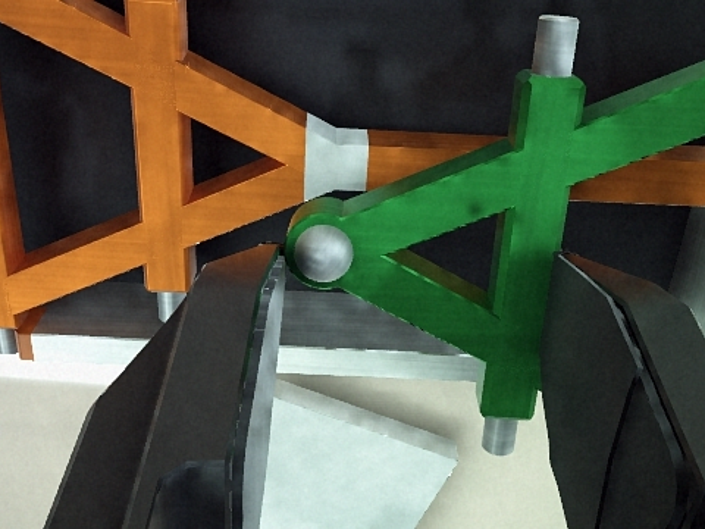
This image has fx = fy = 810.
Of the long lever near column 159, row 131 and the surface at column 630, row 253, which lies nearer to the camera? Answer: That would be the long lever near column 159, row 131.
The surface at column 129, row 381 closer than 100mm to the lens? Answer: yes
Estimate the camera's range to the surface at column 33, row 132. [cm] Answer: I'd estimate 15cm.
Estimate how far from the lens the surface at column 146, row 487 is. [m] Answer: That's 0.06m.
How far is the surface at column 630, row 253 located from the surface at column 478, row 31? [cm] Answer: About 5cm apart.
